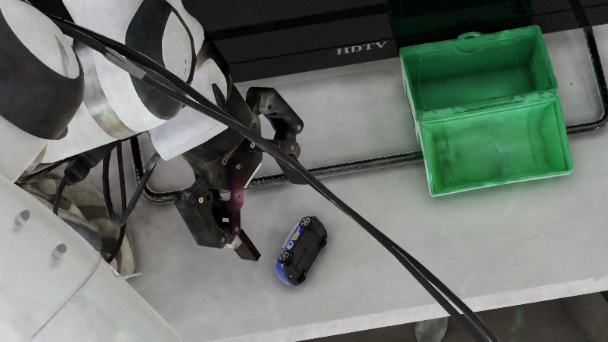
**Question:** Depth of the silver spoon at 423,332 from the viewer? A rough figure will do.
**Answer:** About 2.2 meters

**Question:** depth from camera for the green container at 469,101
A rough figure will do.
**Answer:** About 2.1 meters

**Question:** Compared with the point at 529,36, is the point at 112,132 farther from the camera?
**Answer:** No

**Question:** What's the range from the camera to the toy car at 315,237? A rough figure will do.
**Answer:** About 2.0 meters

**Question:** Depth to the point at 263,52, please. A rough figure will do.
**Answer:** About 2.0 meters

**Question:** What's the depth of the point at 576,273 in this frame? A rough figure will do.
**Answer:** About 2.0 meters

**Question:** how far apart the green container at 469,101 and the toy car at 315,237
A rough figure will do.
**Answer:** About 0.2 meters

